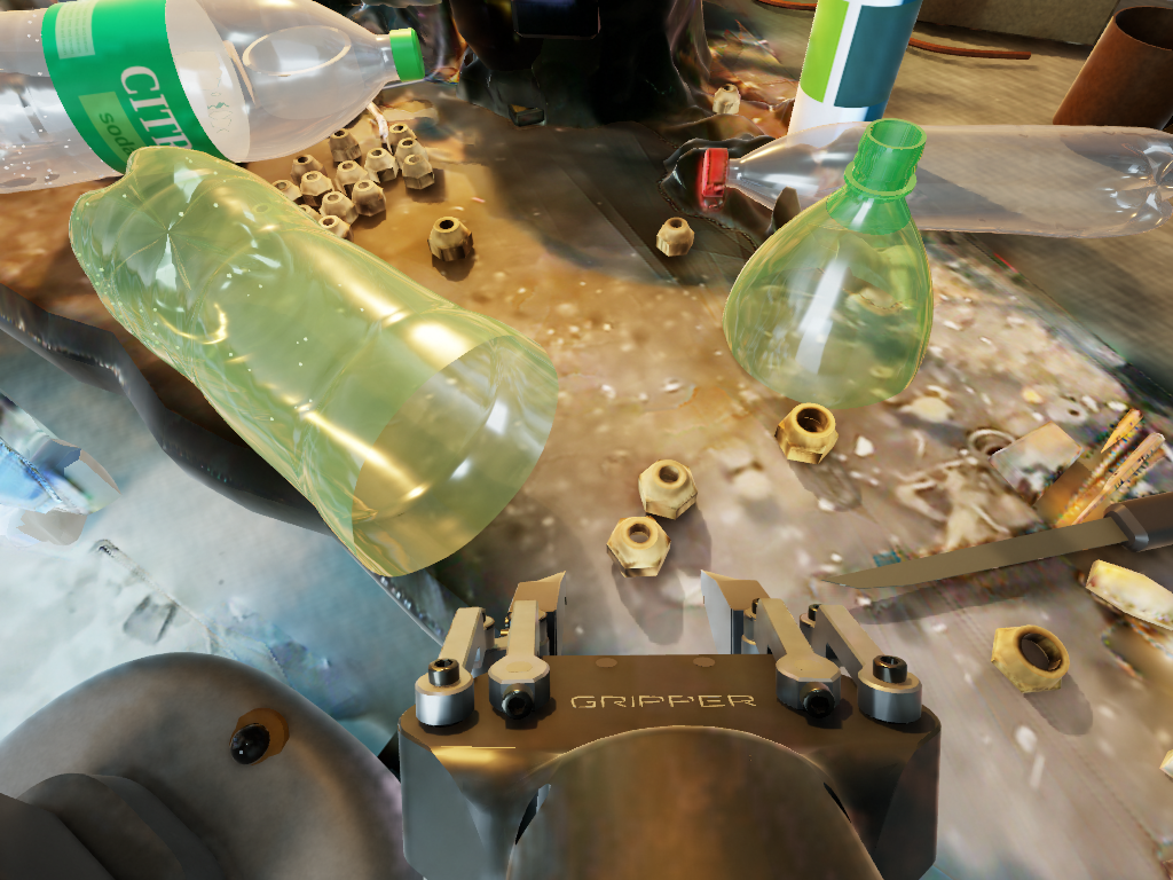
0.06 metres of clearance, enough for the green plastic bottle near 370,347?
No.

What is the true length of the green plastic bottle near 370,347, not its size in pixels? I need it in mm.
237 millimetres.

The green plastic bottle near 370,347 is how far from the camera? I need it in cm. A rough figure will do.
22 centimetres.

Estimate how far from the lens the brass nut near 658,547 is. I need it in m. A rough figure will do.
0.27 metres.

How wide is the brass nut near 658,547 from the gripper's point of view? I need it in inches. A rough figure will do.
1 inch.

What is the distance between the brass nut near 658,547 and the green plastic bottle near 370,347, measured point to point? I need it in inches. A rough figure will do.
5 inches.

